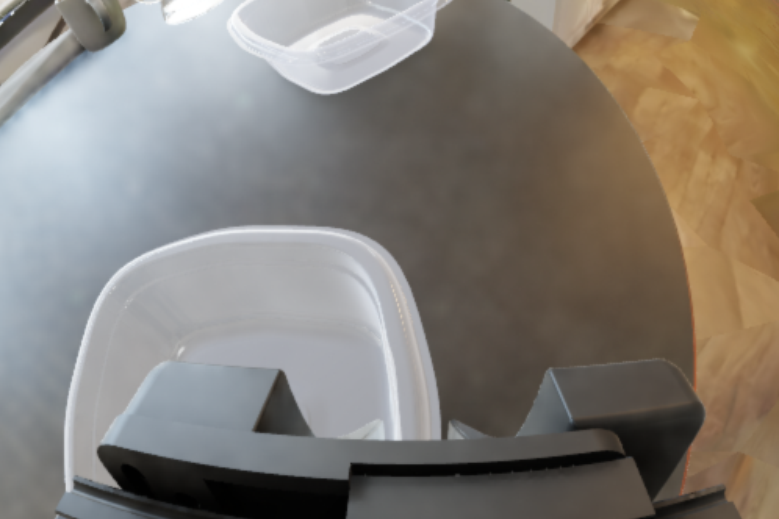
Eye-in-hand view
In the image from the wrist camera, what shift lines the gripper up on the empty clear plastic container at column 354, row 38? Left: 4.3 cm and up: 13.8 cm.
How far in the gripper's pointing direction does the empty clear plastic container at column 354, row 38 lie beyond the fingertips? 20.5 cm.
